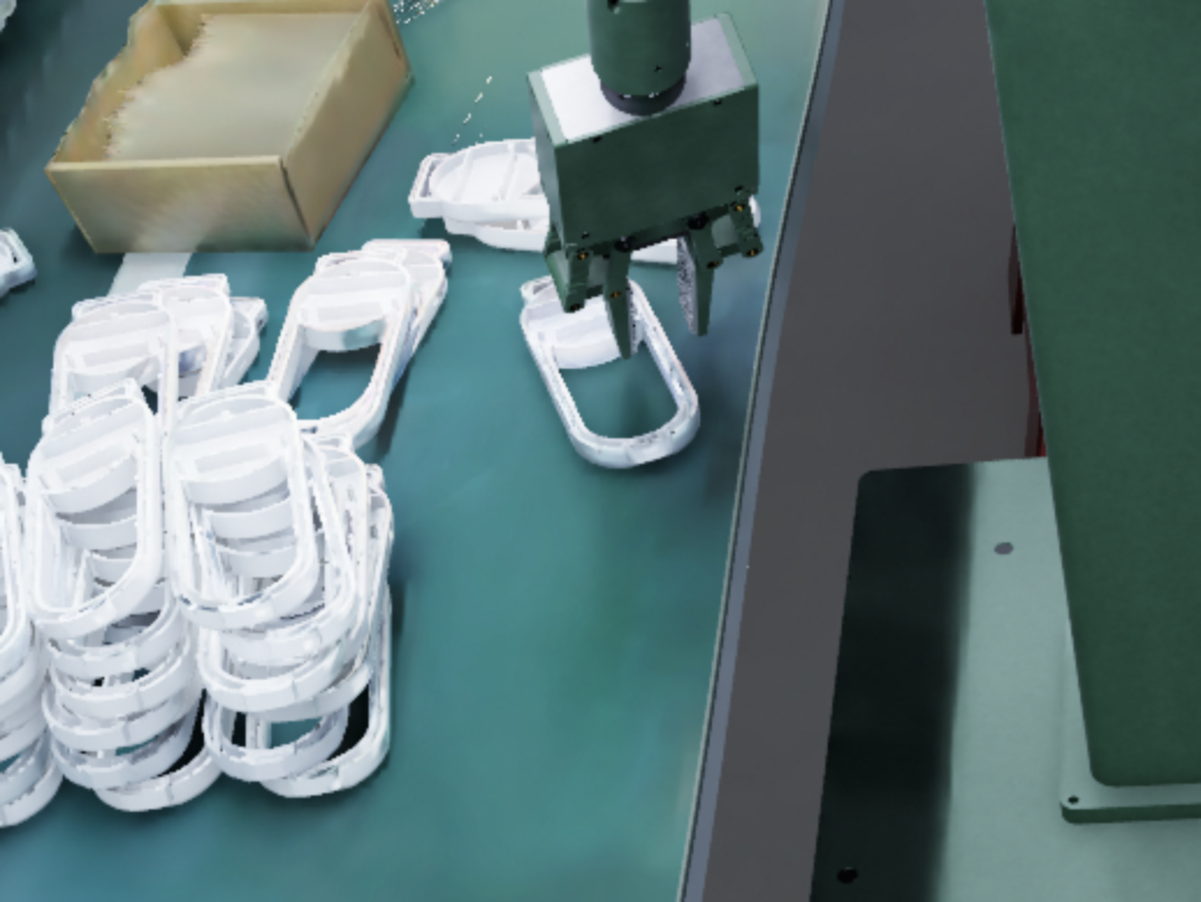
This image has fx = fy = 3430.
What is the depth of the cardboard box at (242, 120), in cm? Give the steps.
True span ≈ 18.1 cm
Endpoints: (71, 123), (393, 119)
Span in pixels = √((393 - 71)² + (123 - 119)²) = 322 px
Distance = focal length × true span / span in pixels = 3430 × 18.1 / 322 = 192.8 cm
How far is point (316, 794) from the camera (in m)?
1.48
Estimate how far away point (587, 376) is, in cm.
170.1
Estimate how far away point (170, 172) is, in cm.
184.7
